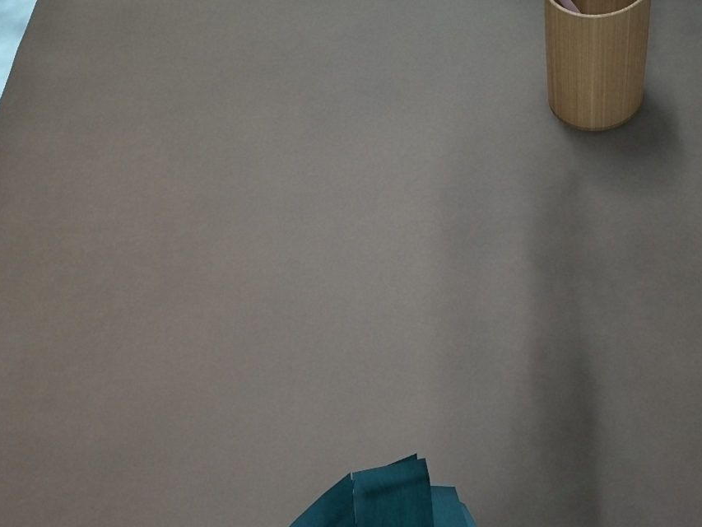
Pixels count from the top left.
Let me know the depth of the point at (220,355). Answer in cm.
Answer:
77.4 cm
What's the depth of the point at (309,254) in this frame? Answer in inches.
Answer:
32.1 in
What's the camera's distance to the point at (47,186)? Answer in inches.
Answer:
36.1 in
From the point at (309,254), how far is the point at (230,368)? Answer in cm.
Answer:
11.8 cm
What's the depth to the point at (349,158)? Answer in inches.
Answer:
34.1 in
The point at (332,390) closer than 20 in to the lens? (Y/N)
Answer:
N
